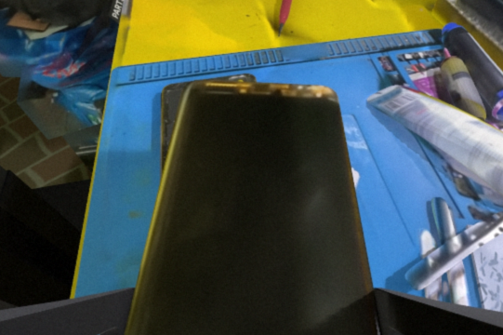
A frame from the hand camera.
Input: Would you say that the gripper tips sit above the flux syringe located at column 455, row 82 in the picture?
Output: No.
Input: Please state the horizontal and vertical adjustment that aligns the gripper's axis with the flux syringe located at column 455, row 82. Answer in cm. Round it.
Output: Right: 15 centimetres, up: 9 centimetres.
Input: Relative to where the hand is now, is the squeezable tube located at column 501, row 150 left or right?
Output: Right.
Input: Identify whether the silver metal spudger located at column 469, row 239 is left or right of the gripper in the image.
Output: Right.
